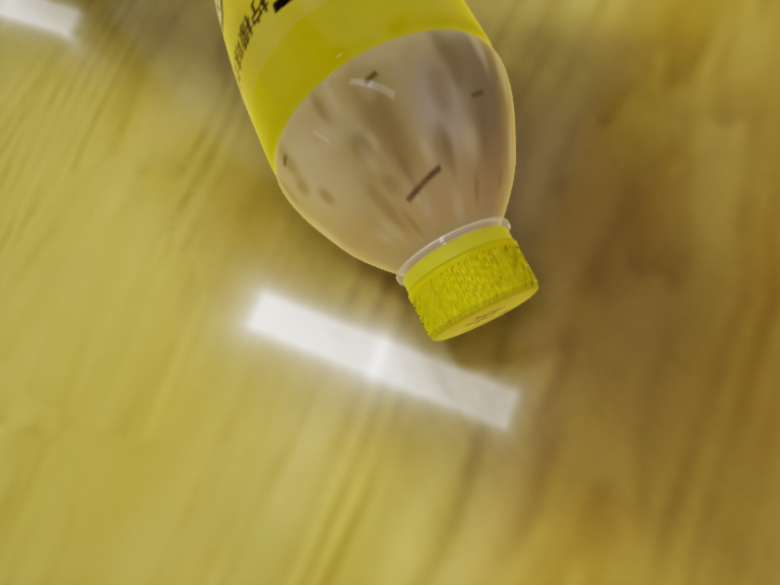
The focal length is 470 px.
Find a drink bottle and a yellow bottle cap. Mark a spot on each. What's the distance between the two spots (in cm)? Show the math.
Drink bottle: at (407, 146), depth ≈ 10.0 cm
Yellow bottle cap: at (465, 294), depth ≈ 10.5 cm
Difference in the image plane ≈ 3.4 cm
Depth difference = 10.5 − 10.0 = 0.5 cm
Straight-line distance = √(difference in the image plane² + depth difference²) = √(3.4² + 0.5²) = 3.4 cm
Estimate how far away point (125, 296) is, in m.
0.166
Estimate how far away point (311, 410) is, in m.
0.151
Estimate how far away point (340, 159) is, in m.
0.103
